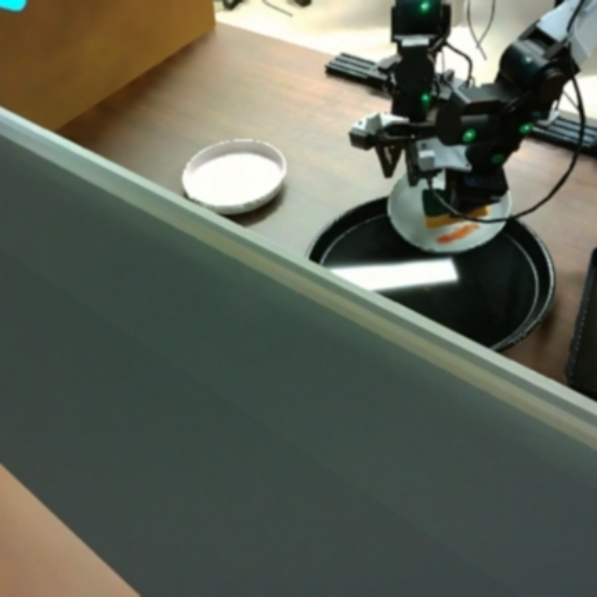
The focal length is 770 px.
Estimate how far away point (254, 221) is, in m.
1.305
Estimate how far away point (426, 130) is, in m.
1.166
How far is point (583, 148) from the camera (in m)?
1.286
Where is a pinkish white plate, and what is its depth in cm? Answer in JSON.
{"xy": [228, 178], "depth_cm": 138.0}
